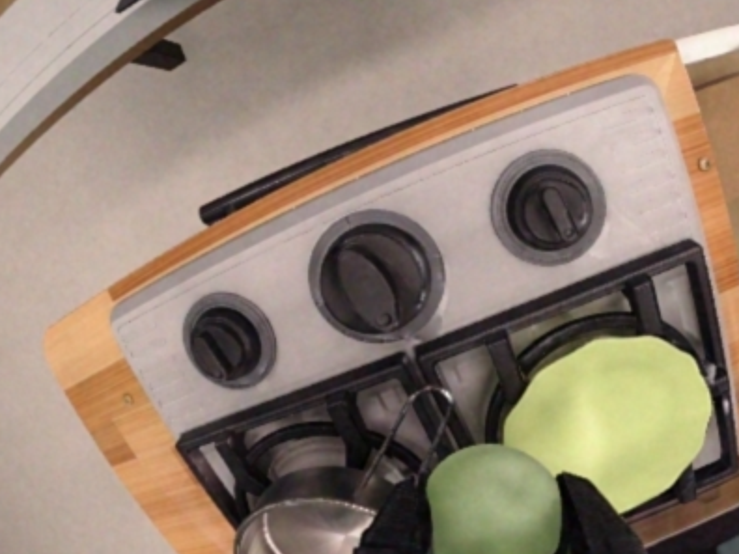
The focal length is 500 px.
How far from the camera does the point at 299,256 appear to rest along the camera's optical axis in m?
0.218

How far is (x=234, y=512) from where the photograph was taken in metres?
0.254

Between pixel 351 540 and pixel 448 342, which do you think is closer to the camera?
pixel 448 342

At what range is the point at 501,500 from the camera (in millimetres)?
111

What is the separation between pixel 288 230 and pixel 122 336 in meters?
0.112

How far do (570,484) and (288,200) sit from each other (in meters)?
0.166

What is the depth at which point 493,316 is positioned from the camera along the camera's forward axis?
0.691 feet

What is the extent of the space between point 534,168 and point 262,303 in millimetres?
132

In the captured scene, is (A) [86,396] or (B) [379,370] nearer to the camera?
(B) [379,370]

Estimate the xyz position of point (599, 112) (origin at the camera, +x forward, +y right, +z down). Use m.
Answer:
(0.183, 0.092, -0.069)

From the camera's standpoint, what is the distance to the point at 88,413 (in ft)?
0.911

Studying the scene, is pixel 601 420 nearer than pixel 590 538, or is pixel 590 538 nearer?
pixel 590 538

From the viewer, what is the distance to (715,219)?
7.66 inches

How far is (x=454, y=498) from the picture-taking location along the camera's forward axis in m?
0.115

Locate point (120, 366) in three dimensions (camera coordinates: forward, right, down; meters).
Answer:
(0.263, -0.145, 0.048)

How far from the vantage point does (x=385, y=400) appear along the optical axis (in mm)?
229

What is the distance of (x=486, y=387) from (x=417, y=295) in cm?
5.7
